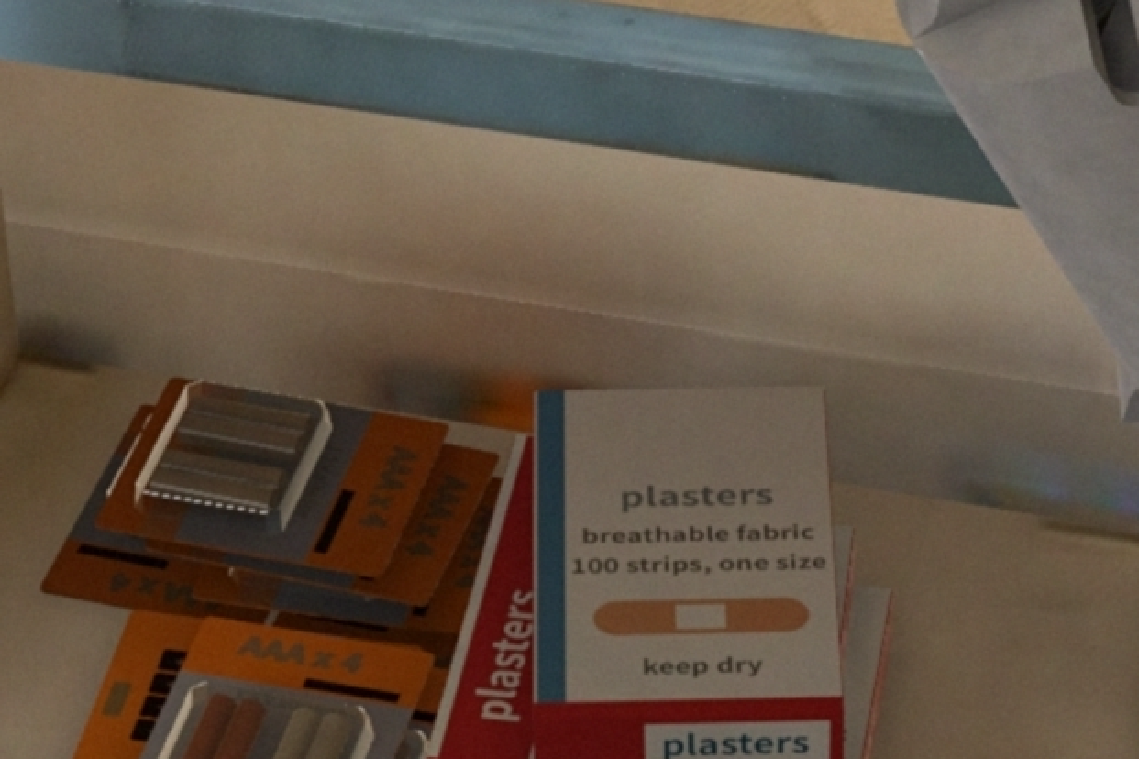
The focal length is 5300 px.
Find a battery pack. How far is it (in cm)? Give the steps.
Location: (329, 472)
Endpoints: (132, 451), (416, 501)
Span in the image = √((416 − 132)² + (501 − 451)²) = 288 px
True span ≈ 10.4 cm
Depth = focal length × true span / span in the image = 5300 × 10.4 / 288 = 191.4 cm
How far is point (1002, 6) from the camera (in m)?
0.900
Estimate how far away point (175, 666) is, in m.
1.825
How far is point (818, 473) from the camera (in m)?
1.771
